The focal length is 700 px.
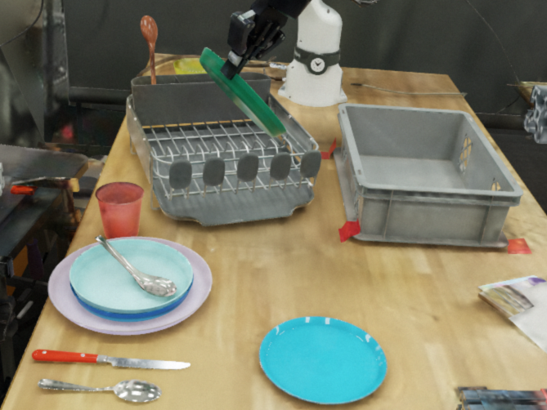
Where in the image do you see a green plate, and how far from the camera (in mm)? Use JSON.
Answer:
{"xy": [246, 95], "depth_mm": 1027}

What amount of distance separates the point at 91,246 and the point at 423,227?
1.905 ft

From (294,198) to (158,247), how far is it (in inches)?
12.28

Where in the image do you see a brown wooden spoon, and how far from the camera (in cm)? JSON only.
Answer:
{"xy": [149, 28], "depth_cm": 147.8}

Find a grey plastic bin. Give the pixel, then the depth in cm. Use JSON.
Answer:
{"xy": [377, 156], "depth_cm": 157.7}

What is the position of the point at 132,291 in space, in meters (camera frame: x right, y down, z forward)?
(-0.213, 0.131, 1.058)

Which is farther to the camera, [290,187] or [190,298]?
[290,187]

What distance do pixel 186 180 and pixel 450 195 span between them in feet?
1.514

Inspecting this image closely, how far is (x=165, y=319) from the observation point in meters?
1.021

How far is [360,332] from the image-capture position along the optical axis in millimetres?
1014

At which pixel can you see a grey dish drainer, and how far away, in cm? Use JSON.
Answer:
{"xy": [196, 171], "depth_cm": 138.6}

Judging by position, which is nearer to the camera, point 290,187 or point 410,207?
point 410,207

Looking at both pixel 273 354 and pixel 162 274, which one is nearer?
pixel 273 354

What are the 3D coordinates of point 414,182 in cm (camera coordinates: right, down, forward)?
(30.0, -4.8, 148.0)

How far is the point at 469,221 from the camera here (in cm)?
124.5

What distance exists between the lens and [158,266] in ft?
3.679

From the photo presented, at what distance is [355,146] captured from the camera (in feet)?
4.375

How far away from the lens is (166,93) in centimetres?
145.5

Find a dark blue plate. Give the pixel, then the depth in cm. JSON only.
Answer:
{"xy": [156, 314], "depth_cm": 101.3}

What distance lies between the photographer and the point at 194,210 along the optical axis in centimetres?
127.1

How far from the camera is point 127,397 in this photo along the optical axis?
2.878ft

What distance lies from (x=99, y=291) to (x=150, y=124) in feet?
1.725
